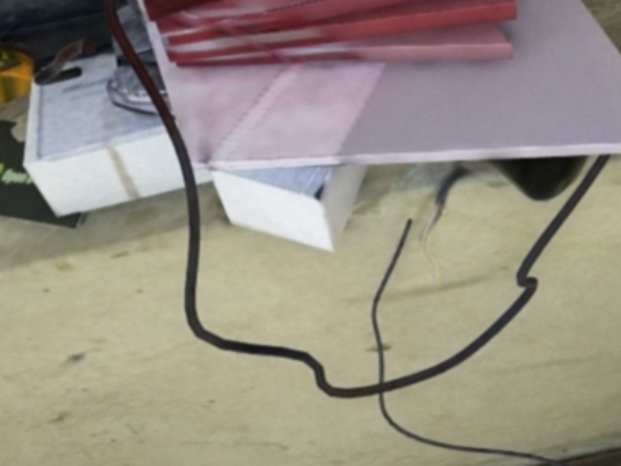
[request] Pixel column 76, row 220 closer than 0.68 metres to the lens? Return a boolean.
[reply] True
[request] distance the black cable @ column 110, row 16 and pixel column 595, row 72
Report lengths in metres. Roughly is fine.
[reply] Approximately 0.20 metres
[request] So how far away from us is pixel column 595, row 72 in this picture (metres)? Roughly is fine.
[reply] Approximately 0.43 metres
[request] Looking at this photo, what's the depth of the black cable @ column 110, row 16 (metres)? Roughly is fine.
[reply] Approximately 0.42 metres
